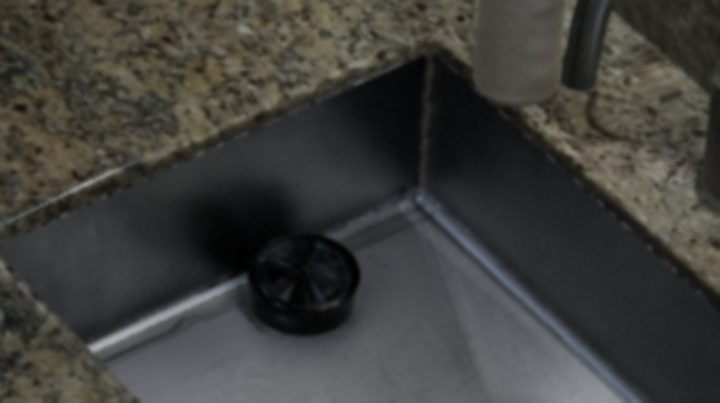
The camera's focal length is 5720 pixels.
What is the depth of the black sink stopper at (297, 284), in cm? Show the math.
Real span ≈ 8.0 cm
Edge pixels: (246, 284), (357, 284)
Apparent span = 357 − 246 = 111 px
Depth = focal length × real span / apparent span = 5720 × 8.0 / 111 = 412.3 cm
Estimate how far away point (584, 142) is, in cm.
404.9
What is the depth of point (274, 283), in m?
4.130
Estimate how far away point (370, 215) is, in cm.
421.3
